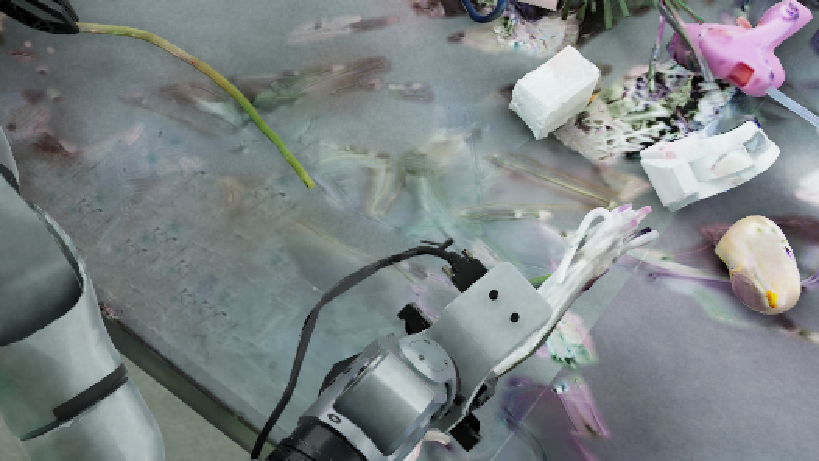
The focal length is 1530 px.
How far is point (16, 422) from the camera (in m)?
0.76
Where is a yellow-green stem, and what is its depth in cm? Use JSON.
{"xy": [232, 94], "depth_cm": 118.9}
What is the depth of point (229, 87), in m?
1.19
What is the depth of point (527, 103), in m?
1.25
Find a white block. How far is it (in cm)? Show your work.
Location: (553, 102)
Opposite edges: (521, 119), (590, 62)
Size in the image = √((590 − 521)² + (119 − 62)²) = 89 px
Real size ≈ 7.2 cm
Depth = focal length × real size / size in the image = 1530 × 7.2 / 89 = 123.8 cm
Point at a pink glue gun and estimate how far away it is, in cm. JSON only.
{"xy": [741, 66], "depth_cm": 131.3}
